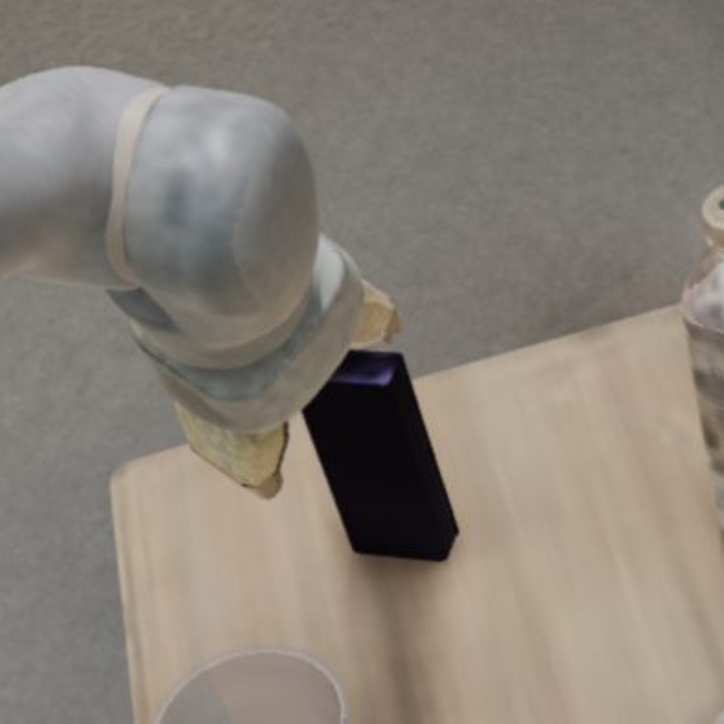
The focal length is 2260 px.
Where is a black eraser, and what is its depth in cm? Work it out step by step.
Pixel: (373, 503)
Edges: (326, 479), (430, 444)
Span in the image = sqrt((430 - 326)^2 + (479 - 444)^2) = 110 px
True span: about 6.0 cm
Distance from the camera = focal length * true span / span in the image = 2260 * 6.0 / 110 = 123.3 cm
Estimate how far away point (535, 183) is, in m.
2.160
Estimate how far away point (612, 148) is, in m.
2.164
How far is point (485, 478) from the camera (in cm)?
126.5
